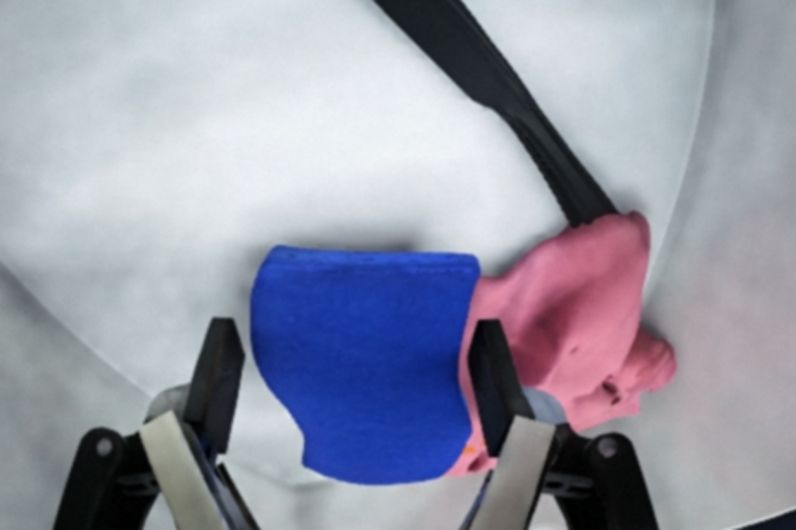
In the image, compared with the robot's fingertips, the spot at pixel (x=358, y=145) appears higher.
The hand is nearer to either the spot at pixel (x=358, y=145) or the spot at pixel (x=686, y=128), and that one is the spot at pixel (x=358, y=145).
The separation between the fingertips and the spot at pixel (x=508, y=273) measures 2 inches.
